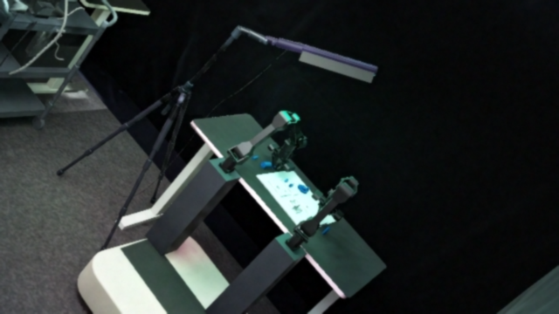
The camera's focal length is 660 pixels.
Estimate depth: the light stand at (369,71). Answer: Its depth is about 3.12 m.
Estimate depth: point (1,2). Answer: Its depth is about 3.00 m.
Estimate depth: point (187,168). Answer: Its depth is about 3.75 m.
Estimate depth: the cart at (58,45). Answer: Its depth is about 3.32 m.
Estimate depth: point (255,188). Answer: Its depth is about 3.30 m.
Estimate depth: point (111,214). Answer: Its depth is about 3.70 m.
